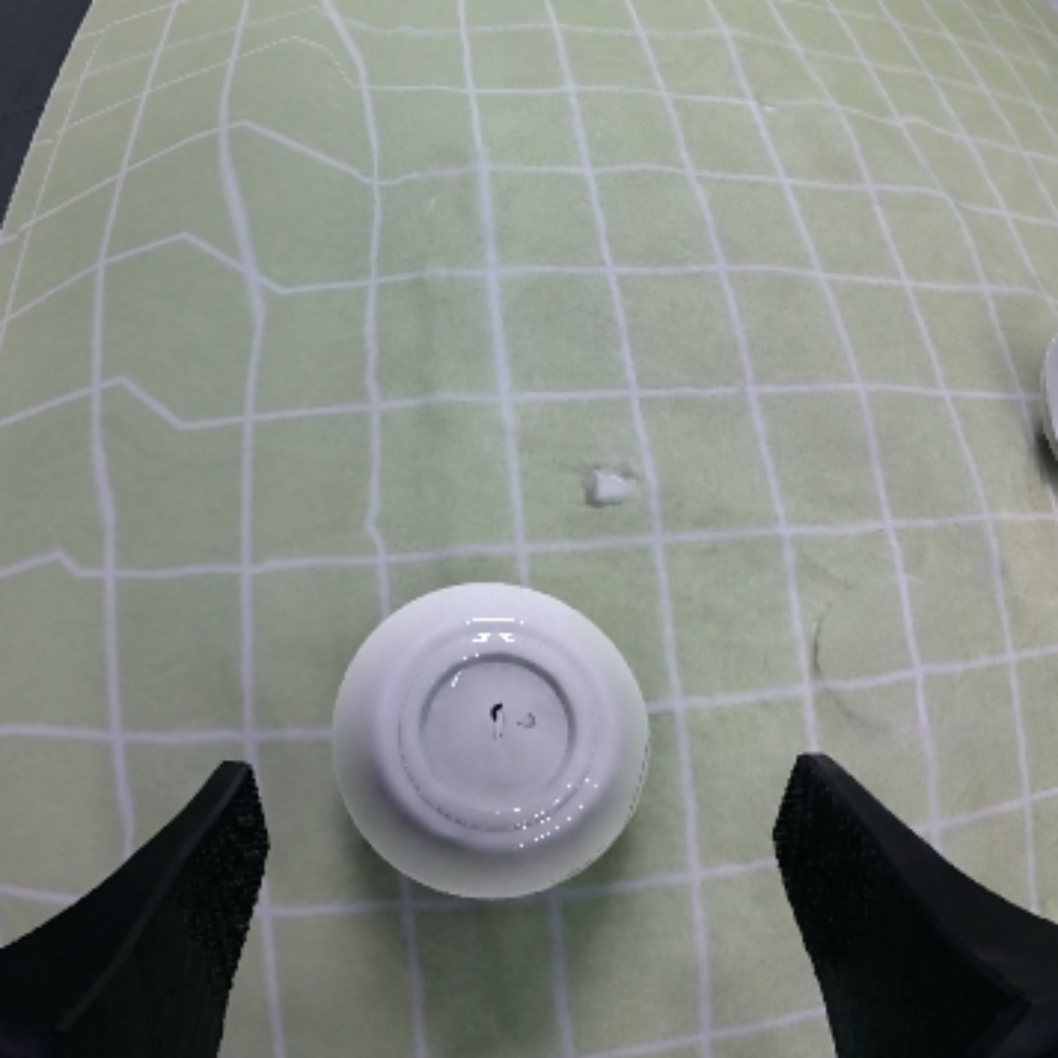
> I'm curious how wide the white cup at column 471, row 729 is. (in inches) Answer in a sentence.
The white cup at column 471, row 729 has a width of 2.4 inches.
